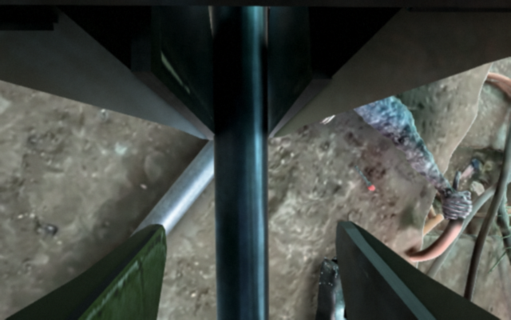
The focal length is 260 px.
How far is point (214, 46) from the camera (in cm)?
8.2
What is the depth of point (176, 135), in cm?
21.5
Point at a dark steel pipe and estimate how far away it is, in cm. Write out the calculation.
Location: (240, 122)
Edges: (214, 163), (268, 162)
Apparent size = √((268 − 214)² + (163 − 162)²) = 54 px
Real size ≈ 1.8 cm
Distance from the camera = focal length × real size ÷ apparent size = 260 × 1.8 ÷ 54 = 8.7 cm
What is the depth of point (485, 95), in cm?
47.5
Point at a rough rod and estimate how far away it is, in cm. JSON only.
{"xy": [380, 111], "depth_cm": 20.4}
